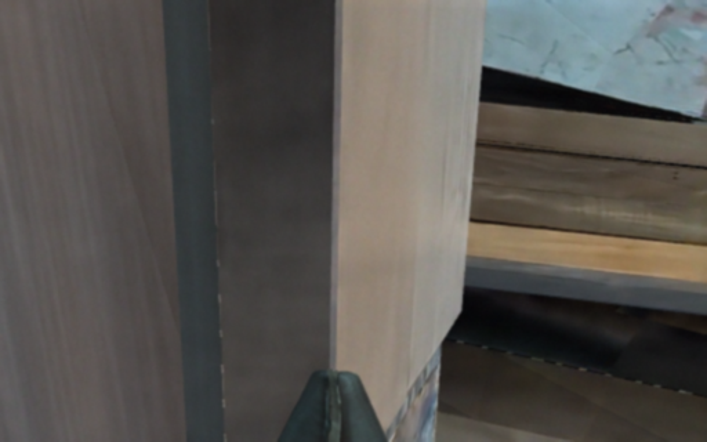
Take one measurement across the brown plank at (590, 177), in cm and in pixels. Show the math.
Physical span ≈ 3.7 cm
Edges: (588, 197), (593, 157)
Apparent span = √((593 - 588)² + (197 - 157)²) = 40 px
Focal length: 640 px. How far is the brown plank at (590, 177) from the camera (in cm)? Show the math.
Distance from the camera = focal length × physical span / apparent span = 640 × 3.7 / 40 = 59.2 cm
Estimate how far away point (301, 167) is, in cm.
13.4
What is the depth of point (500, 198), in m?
0.607
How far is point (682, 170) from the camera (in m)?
0.592
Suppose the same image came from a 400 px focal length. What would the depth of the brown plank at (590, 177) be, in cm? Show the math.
Distance from the camera = focal length × physical span / apparent span = 400 × 3.7 / 40 = 37.0 cm
